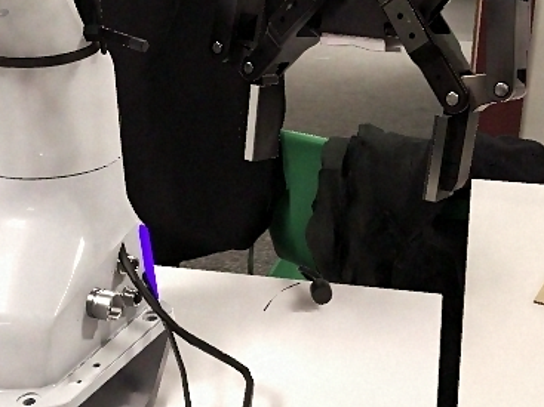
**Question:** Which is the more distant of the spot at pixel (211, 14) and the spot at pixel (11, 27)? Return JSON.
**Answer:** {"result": "spot at pixel (211, 14)"}

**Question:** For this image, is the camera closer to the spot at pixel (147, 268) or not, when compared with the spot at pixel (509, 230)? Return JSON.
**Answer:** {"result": true}

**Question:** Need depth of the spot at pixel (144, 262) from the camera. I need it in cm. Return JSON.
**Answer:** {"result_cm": 63.5}

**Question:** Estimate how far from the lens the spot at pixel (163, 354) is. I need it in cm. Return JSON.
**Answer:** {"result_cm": 63.0}

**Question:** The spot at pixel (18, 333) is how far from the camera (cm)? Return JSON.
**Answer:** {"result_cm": 52.6}

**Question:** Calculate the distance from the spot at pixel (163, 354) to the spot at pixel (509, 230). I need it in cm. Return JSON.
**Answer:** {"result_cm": 51.3}

